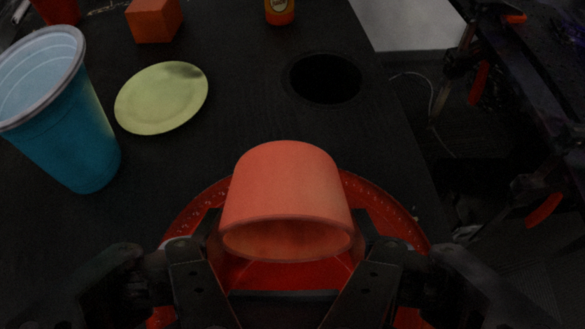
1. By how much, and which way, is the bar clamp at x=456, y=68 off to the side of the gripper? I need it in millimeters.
221 millimeters to the right.
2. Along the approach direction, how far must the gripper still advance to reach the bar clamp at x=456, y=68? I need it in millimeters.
303 millimeters.
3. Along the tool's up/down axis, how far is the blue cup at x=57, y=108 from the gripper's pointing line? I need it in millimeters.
58 millimeters up.
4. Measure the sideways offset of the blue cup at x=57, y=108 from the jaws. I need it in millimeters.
148 millimeters to the left.
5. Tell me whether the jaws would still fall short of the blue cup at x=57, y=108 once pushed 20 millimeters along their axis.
Yes.
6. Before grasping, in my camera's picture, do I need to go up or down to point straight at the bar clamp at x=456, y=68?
Up.
